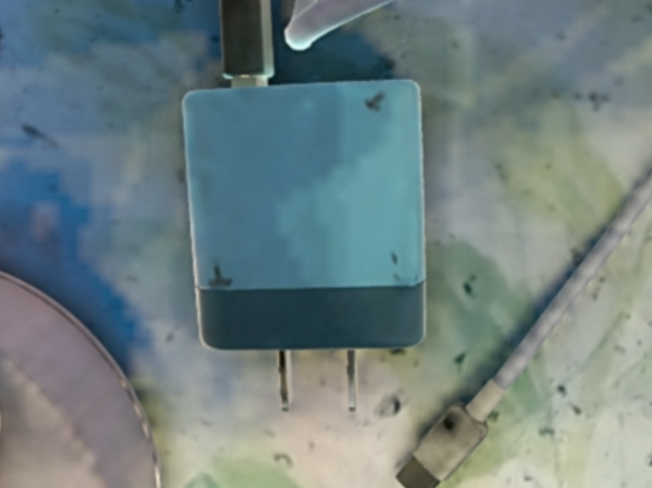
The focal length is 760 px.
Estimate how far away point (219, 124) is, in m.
0.122
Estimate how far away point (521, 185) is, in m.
0.144
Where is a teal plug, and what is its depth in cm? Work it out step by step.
Location: (340, 198)
Opposite edges: (186, 171), (422, 162)
Size in pixels = √((422 - 186)² + (171 - 162)²) = 236 px
True size ≈ 3.9 cm
Depth = focal length × true size / size in pixels = 760 × 3.9 / 236 = 12.6 cm
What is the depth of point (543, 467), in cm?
15.4
